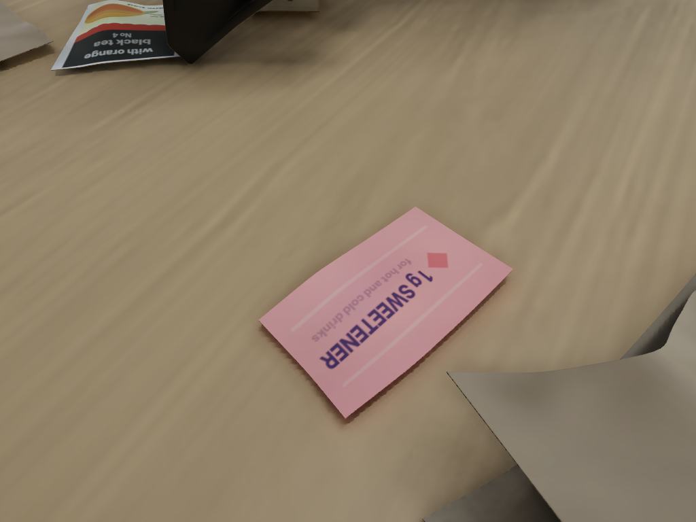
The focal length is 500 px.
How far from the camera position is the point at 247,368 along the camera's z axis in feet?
0.370

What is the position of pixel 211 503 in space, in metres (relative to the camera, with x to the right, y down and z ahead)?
(-0.026, 0.046, 0.094)

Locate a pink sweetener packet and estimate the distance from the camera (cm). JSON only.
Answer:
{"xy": [349, 319], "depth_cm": 11.7}

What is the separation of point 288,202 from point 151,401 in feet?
0.225

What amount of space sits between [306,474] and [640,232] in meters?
0.110

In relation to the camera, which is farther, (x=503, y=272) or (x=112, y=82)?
(x=112, y=82)

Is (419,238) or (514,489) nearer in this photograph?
(514,489)

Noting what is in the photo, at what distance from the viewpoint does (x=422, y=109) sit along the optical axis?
18.3 cm

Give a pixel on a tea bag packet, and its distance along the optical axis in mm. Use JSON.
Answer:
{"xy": [107, 31], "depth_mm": 218}

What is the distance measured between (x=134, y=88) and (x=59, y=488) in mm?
155

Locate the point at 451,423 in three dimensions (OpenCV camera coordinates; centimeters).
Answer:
(2.1, 3.4, 10.3)

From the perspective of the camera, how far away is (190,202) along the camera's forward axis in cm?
15.2

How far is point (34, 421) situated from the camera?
106mm

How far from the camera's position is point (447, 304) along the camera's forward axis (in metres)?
0.119

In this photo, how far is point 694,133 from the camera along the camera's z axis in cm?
16.8

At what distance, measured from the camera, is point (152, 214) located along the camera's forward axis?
0.487 feet

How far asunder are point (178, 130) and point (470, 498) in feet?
0.491

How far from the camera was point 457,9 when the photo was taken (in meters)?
0.241

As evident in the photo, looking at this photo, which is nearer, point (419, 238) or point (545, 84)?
point (419, 238)
